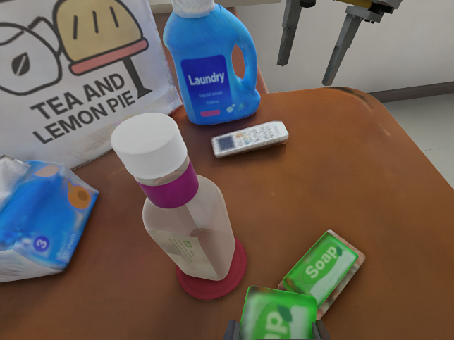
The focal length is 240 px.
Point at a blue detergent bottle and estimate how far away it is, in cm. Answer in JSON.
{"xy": [195, 29], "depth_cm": 34.0}
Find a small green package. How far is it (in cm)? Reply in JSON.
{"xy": [313, 277], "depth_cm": 25.4}
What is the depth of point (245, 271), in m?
0.300
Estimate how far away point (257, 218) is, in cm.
34.4
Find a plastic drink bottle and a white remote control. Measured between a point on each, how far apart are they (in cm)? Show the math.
Plastic drink bottle: at (194, 204), depth ≈ 18.5 cm
White remote control: at (223, 144), depth ≈ 41.3 cm
Difference in the image plane ≈ 10.1 cm
Depth difference = 41.3 − 18.5 = 22.8 cm
Distance = √(difference in the image plane² + depth difference²) = √(10.1² + 22.8²) = 24.9 cm
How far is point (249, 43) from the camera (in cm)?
38.9
